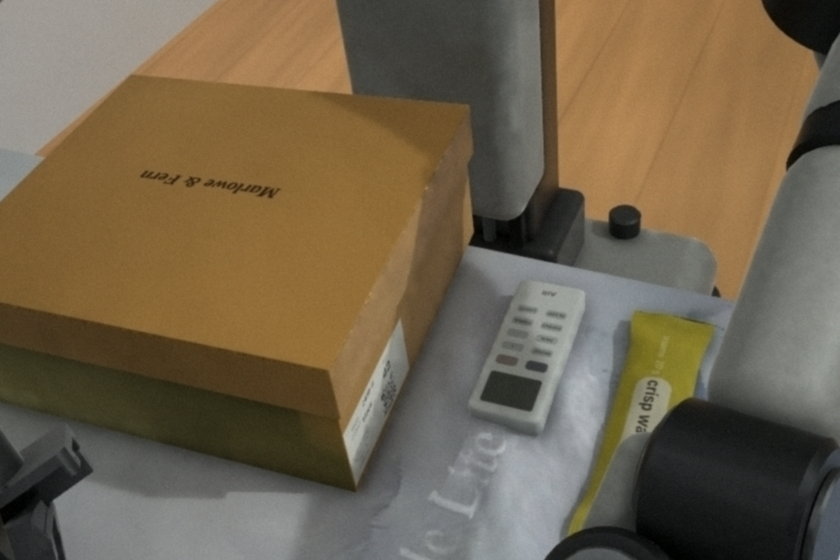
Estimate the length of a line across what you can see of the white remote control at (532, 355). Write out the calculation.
Real span: about 4.8 cm
Endpoints: (493, 342), (564, 366)
Span in the image = sqrt((564 - 493)^2 + (366 - 342)^2) = 75 px
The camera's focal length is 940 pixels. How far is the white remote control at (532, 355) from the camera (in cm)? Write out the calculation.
Depth = focal length * real span / span in the image = 940 * 4.8 / 75 = 60.2 cm
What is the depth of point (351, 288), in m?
0.534
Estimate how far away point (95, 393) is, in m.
0.604
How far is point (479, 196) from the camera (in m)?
0.903
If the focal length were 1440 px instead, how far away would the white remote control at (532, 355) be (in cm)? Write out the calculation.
Depth = focal length * real span / span in the image = 1440 * 4.8 / 75 = 92.2 cm
